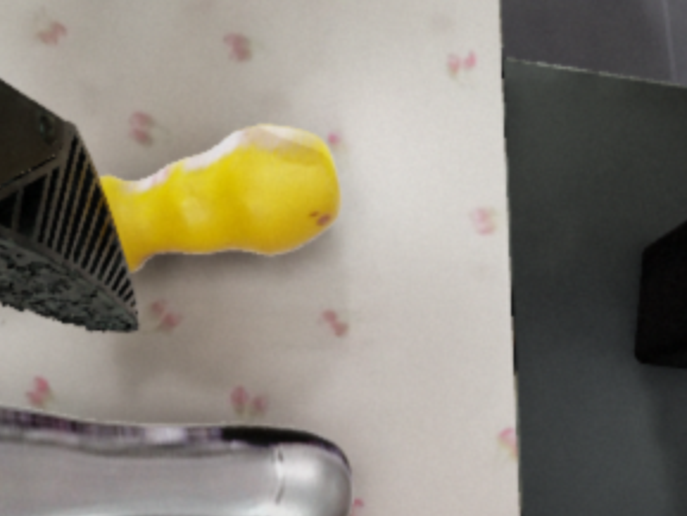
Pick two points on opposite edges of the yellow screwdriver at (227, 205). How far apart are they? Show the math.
Physical span ≈ 2.7 cm
Endpoints: (210, 150), (243, 252)
Span in pixels = √((243 - 210)² + (252 - 150)²) = 107 px
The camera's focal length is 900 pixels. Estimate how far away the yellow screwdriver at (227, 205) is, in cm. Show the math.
Depth = focal length × physical span / span in pixels = 900 × 2.7 / 107 = 22.7 cm
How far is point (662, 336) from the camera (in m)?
1.001
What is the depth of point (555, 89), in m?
1.110
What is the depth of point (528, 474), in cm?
106.4
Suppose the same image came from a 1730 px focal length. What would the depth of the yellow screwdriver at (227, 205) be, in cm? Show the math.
Depth = focal length × physical span / span in pixels = 1730 × 2.7 / 107 = 43.7 cm
